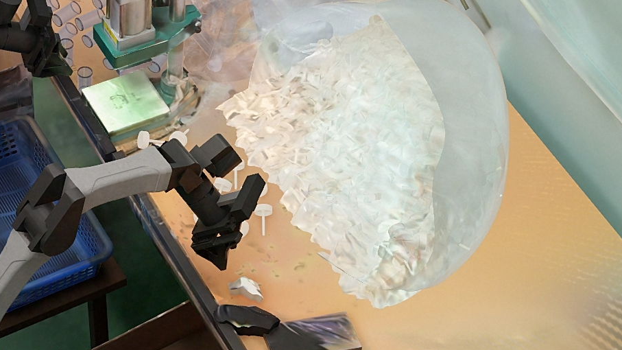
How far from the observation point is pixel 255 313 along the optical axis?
3467mm

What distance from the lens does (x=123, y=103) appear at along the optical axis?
376.5cm

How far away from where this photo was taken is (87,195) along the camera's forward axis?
10.392 ft

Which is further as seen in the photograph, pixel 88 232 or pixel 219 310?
pixel 88 232

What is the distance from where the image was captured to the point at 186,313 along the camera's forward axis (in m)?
3.641

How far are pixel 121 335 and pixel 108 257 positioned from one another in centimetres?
21.7

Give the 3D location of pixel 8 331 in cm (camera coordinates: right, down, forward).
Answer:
(-57.4, 29.6, 371.1)

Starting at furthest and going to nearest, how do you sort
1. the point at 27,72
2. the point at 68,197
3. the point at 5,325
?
the point at 27,72 → the point at 5,325 → the point at 68,197

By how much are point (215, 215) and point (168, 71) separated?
49.0cm

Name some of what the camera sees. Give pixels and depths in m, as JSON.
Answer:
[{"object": "flat rectangular box", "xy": [341, 339], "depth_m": 3.468}, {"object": "crumpled white scrap", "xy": [241, 287], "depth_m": 3.520}]

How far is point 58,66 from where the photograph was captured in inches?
146.54

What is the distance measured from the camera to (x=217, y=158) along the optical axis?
3.346 metres

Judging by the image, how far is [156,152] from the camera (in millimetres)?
3278

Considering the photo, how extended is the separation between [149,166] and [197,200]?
0.148 meters

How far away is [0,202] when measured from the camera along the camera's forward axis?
389.6 cm

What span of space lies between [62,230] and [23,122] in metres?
0.796

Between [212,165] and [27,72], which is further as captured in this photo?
[27,72]

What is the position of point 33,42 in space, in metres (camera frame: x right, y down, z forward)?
(-0.519, -0.248, 3.669)
